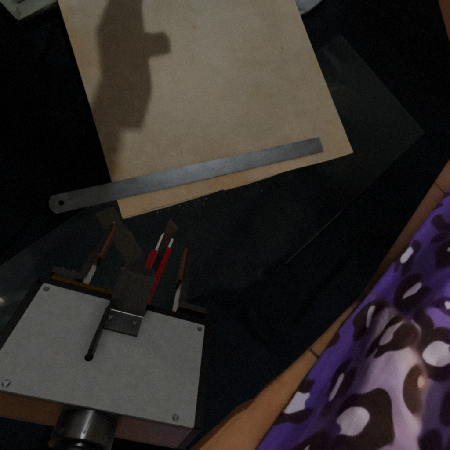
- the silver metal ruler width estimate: 0.027 metres
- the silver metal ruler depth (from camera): 0.502 metres
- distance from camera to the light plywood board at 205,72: 0.525 metres
